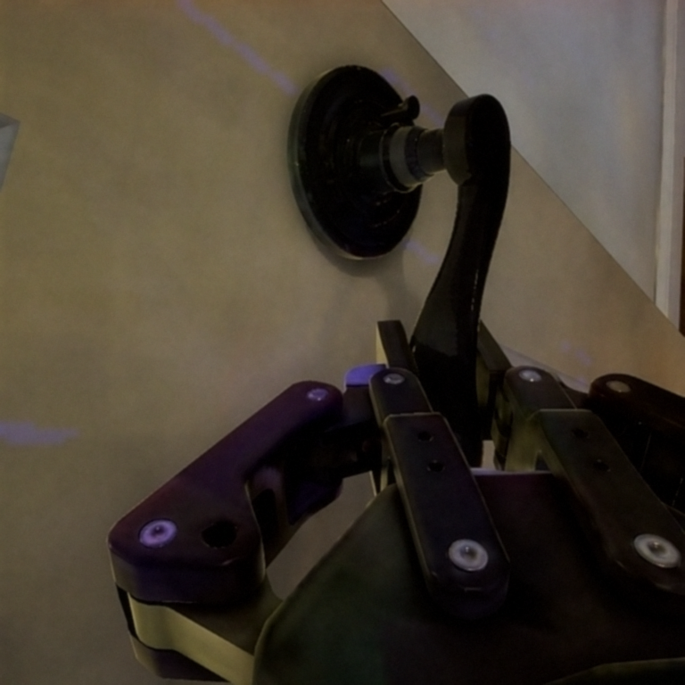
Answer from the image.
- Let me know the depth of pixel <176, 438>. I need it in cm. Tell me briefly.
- Roughly 15cm from the viewpoint.
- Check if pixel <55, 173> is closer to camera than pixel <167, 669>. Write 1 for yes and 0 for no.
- 0
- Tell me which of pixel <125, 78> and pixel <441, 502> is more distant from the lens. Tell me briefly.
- Looks like pixel <125, 78>.
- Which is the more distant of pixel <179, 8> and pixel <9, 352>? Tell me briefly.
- It's pixel <179, 8>.
